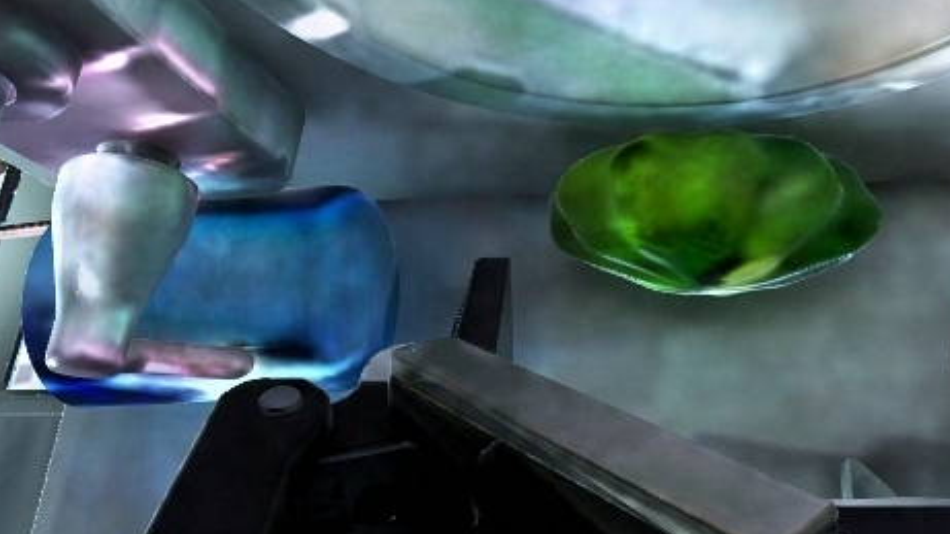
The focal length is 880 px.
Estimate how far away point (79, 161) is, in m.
0.179
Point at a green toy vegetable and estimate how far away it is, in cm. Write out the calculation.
Pixel: (699, 229)
Edges: (550, 211), (881, 211)
Size in pixels = 881 - 550 = 331 px
Actual size ≈ 7.4 cm
Distance from the camera = focal length × actual size / size in pixels = 880 × 7.4 / 331 = 19.7 cm
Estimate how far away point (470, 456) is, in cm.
9.6
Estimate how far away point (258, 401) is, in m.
0.106
